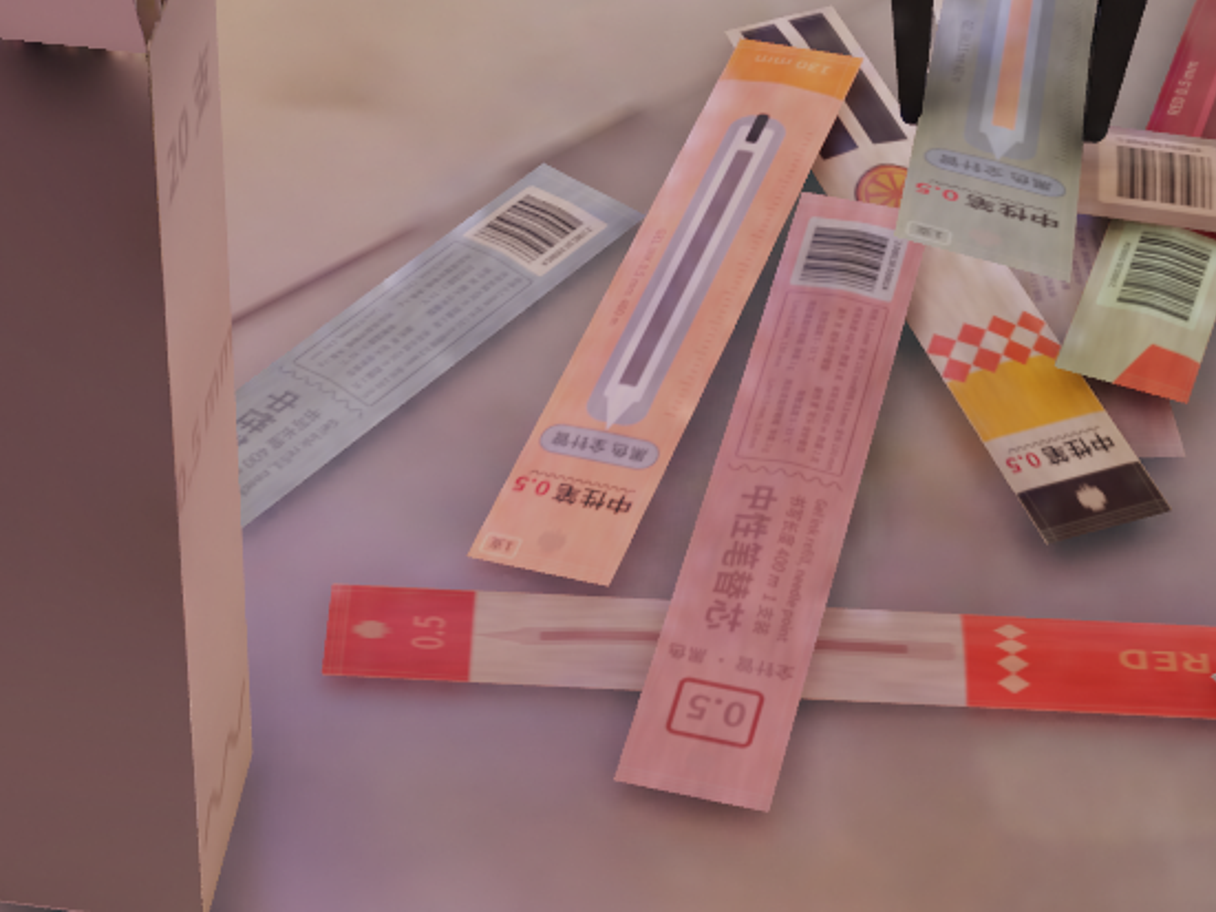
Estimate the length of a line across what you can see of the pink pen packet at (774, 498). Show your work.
True size ≈ 2.8 cm
Endpoints: (710, 481), (849, 519)
Size in the image = √((849 - 710)² + (519 - 481)²) = 144 px
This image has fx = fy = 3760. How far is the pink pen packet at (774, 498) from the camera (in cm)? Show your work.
Distance from the camera = focal length · true size / size in the image = 3760 · 2.8 / 144 = 73.1 cm
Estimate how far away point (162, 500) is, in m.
0.582
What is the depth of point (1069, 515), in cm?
71.9
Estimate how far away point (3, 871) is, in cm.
64.3
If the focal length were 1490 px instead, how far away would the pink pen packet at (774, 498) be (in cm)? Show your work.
Distance from the camera = focal length · true size / size in the image = 1490 · 2.8 / 144 = 29.0 cm
